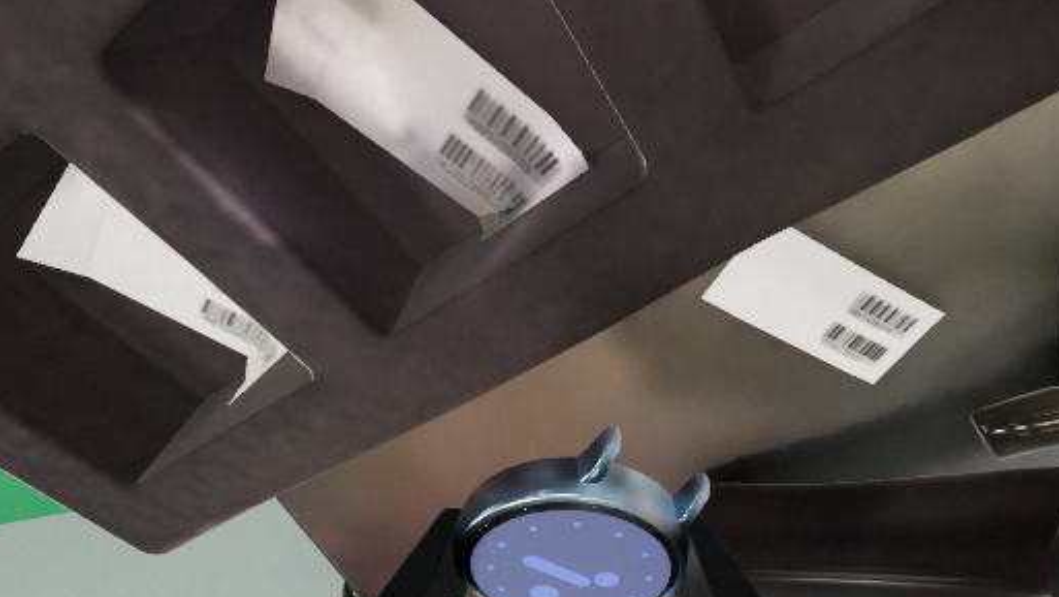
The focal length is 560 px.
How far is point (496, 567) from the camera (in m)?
0.093
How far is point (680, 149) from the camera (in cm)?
8.7
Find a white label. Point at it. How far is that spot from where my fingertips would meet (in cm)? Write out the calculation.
Where the fingertips would meet: at (570, 528), depth ≈ 10.3 cm
White label: at (818, 281), depth ≈ 14.6 cm
Ahead = object depth - fingertip depth = 14.6 - 10.3 = 4.3 cm
Right of the fingertips ≈ 6.4 cm
Down from the fingertips ≈ -5.1 cm
Straight-line distance = sqrt(ahead^2 + right^2 + down^2) = sqrt(4.3^2 + 6.4^2 + (-5.1)^2) = 9.2 cm
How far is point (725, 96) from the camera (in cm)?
8.2
